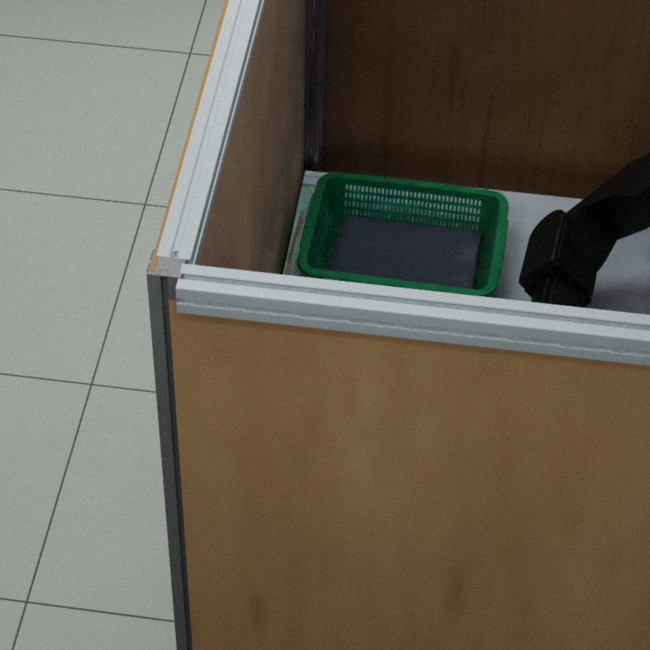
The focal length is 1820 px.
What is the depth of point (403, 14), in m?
3.237
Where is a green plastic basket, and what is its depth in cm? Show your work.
Position in the image: (312, 259)
Endpoints: (305, 222), (505, 244)
Span in the image = √((505 − 305)² + (244 − 222)²) = 201 px
Physical span ≈ 35.6 cm
Distance = focal length × physical span ÷ span in the image = 1820 × 35.6 ÷ 201 = 322.3 cm
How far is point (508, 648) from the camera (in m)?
2.432
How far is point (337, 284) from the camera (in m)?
1.995
